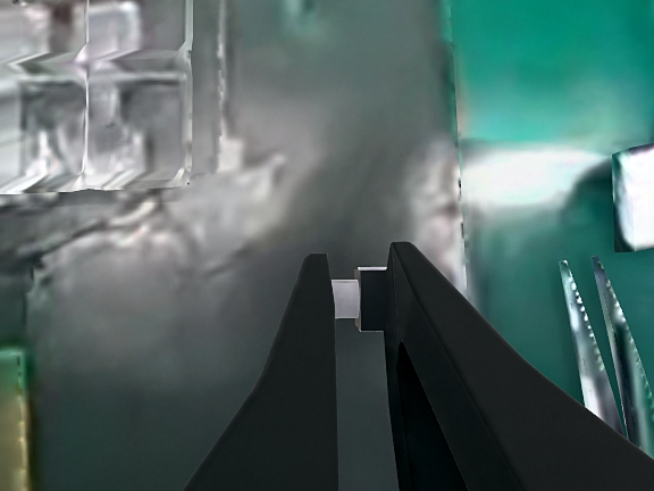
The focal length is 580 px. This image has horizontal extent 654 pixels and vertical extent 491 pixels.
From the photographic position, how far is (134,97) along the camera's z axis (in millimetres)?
112

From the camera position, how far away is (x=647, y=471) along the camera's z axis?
0.044 metres

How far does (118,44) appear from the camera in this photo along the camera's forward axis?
11.2cm

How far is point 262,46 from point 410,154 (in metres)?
0.037

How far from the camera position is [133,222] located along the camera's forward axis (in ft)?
0.372

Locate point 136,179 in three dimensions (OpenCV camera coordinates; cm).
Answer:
(-3.6, -1.3, 10.8)

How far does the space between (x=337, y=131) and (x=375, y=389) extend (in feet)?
0.170

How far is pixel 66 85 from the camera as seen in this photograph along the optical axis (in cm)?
11.0

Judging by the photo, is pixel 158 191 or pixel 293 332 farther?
pixel 158 191

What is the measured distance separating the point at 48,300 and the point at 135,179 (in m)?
0.030

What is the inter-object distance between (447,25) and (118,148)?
0.232 feet

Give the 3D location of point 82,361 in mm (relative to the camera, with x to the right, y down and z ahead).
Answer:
(-48, 23, 112)

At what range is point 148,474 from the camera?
11.1 centimetres

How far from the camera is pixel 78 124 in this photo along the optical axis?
4.38 inches

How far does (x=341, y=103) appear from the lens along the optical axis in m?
0.117

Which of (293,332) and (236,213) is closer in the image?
(293,332)

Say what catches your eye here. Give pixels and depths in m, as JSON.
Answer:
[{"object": "small white block", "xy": [652, 183], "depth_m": 0.115}, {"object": "small black electronic component", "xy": [370, 283], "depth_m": 0.092}, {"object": "metal tweezers", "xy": [638, 429], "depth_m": 0.115}]
